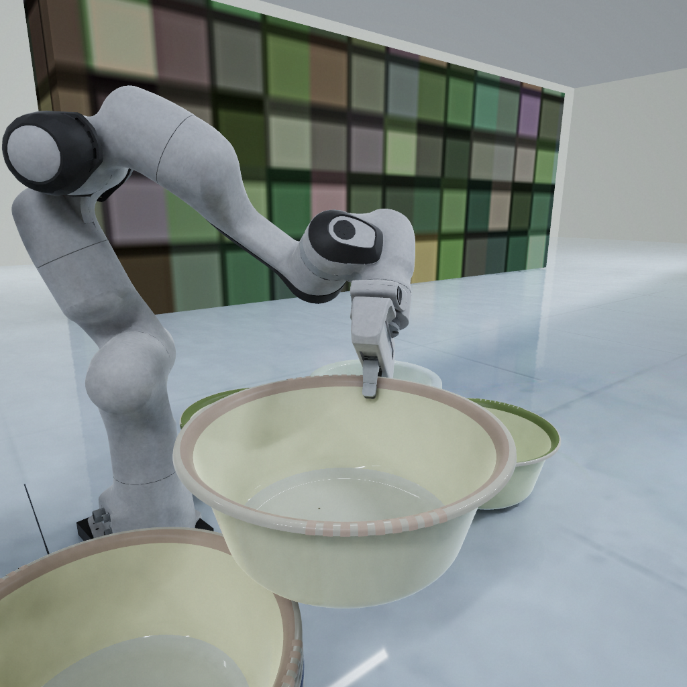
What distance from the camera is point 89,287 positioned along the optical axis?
75.1 cm

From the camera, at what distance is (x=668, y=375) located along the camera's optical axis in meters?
1.935

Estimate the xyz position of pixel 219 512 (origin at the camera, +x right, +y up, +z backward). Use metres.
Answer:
(-0.115, -0.158, -0.474)

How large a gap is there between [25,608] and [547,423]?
101.1cm

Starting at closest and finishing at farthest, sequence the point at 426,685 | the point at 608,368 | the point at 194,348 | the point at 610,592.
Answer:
the point at 426,685
the point at 610,592
the point at 608,368
the point at 194,348

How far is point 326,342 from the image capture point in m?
2.371

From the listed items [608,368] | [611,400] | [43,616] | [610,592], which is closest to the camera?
[43,616]

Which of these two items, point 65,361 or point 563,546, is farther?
point 65,361

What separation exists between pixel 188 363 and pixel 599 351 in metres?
1.767

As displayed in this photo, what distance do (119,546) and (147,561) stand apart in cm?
4.0

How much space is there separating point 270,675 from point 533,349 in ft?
6.613

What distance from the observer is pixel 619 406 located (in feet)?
5.339

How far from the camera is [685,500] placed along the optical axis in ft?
3.608

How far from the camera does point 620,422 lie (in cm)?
150.4

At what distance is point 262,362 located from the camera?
2057mm

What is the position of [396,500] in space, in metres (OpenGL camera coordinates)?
(0.068, -0.202, -0.652)

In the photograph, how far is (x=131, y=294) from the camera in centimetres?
80.4

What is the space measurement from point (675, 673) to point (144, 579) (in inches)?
28.29

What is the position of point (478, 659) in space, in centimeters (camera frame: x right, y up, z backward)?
(18.9, -44.1, -70.9)

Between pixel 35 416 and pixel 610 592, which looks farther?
pixel 35 416

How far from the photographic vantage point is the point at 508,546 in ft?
3.106

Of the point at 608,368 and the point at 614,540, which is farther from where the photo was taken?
the point at 608,368

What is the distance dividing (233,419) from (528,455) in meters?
0.805
